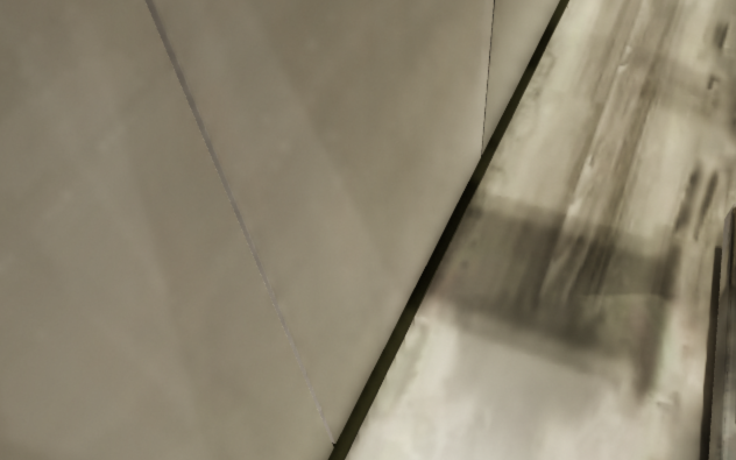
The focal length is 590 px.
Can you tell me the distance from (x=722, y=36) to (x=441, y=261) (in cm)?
76.6

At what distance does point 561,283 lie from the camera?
77.0 centimetres

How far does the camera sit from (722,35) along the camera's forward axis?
3.561 feet

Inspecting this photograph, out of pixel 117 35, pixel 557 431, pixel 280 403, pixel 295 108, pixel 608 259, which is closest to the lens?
pixel 117 35

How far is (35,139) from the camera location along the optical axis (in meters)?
0.220

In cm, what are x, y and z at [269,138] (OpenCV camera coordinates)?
(-5.5, -5.2, 35.2)

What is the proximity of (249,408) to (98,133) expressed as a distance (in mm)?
250

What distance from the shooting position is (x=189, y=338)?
0.337m

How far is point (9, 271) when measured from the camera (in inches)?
8.89

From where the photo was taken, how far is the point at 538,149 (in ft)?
3.061

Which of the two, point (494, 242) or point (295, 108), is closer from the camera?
point (295, 108)

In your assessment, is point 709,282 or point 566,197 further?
point 566,197

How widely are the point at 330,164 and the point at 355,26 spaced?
0.314 ft

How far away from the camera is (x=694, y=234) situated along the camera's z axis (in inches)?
31.45

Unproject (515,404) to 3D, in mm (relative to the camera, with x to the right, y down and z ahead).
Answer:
(174, 206, 672)

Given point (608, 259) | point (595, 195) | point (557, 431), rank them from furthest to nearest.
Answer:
1. point (595, 195)
2. point (608, 259)
3. point (557, 431)

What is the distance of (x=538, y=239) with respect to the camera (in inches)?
32.30

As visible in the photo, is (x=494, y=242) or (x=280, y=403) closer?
(x=280, y=403)

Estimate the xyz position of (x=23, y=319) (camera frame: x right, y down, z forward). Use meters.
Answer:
(-0.126, 0.034, 0.237)

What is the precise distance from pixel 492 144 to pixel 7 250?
78.8 centimetres

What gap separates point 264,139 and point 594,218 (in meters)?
0.624

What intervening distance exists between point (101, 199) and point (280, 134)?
0.128 metres

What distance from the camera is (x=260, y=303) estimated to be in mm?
399
